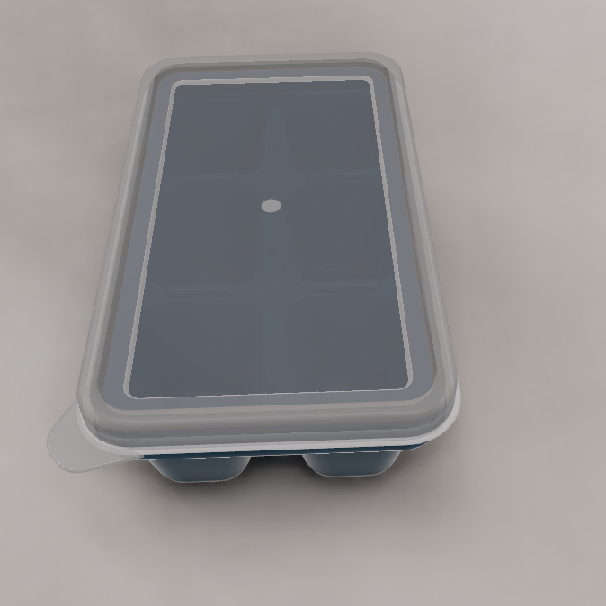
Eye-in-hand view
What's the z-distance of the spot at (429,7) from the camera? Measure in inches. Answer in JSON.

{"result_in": 11.8}

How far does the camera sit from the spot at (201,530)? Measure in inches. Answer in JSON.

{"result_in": 6.5}

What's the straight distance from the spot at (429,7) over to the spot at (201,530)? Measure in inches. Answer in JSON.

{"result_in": 8.4}

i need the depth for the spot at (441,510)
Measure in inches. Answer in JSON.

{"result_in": 6.6}

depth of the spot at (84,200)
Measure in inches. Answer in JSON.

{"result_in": 9.2}

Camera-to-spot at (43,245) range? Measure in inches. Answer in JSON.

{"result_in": 8.7}

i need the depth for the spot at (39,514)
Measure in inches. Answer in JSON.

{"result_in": 6.7}

